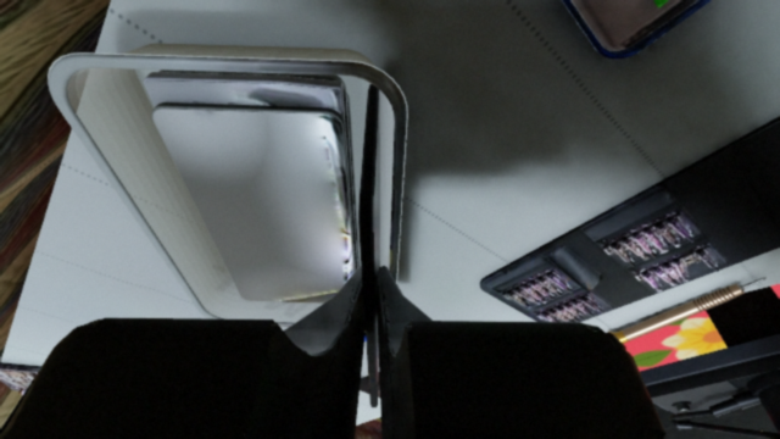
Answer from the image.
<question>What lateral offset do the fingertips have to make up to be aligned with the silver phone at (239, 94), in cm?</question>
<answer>About 4.8 centimeters to the left.</answer>
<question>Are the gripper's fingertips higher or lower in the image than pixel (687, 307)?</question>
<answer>In the image, the gripper's fingertips appear higher than pixel (687, 307).</answer>
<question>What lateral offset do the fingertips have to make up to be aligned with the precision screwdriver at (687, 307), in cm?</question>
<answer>About 21.9 centimeters to the right.</answer>
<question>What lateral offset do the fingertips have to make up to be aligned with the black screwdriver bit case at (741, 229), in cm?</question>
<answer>About 20.6 centimeters to the right.</answer>
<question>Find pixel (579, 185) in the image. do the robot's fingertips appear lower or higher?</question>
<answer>In the image, the robot's fingertips appear lower than pixel (579, 185).</answer>
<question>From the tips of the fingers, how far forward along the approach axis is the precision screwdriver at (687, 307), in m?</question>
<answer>Around 0.054 meters to go.</answer>
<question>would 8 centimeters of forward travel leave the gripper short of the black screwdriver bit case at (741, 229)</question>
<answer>nope</answer>
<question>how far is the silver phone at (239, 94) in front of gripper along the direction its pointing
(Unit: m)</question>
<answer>Still 0.043 meters.</answer>
